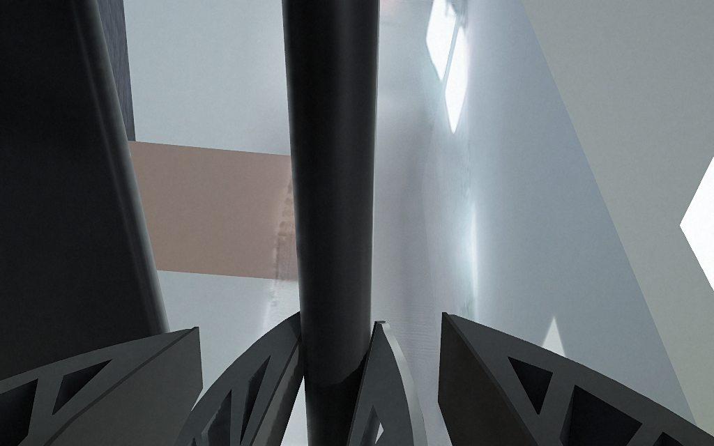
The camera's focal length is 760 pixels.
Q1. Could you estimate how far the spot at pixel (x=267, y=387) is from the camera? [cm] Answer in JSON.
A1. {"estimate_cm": 18.4}

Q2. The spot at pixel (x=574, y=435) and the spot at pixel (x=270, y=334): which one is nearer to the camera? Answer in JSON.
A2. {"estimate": "spot at pixel (x=574, y=435)"}

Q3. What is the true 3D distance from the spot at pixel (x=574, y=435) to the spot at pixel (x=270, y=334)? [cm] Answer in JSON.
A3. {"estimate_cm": 10.8}

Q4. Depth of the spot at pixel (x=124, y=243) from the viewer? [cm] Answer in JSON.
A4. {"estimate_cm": 16.4}

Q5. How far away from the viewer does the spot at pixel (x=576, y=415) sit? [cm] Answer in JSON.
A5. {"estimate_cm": 8.9}

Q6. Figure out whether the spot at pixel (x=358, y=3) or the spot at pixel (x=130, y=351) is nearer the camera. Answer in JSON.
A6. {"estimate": "spot at pixel (x=130, y=351)"}

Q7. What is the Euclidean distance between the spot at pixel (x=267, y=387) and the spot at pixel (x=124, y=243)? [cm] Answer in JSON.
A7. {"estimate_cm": 5.0}

